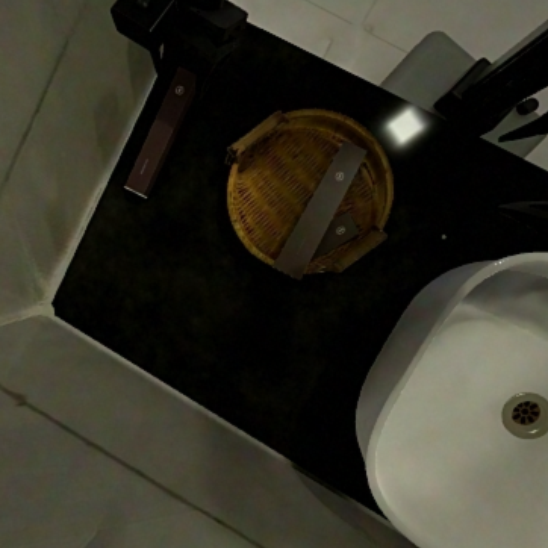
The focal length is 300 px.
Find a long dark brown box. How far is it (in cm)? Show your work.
Pixel: (141, 182)
Opposite edges: (136, 192), (190, 71)
Span in pixels = sqrt((190 - 136)**2 + (192 - 71)**2) = 133 px
True span ~ 18.0 cm
Depth = focal length * true span / span in pixels = 300 * 18.0 / 133 = 40.6 cm
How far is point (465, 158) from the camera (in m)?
0.406
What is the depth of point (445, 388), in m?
0.403
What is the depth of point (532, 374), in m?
0.393
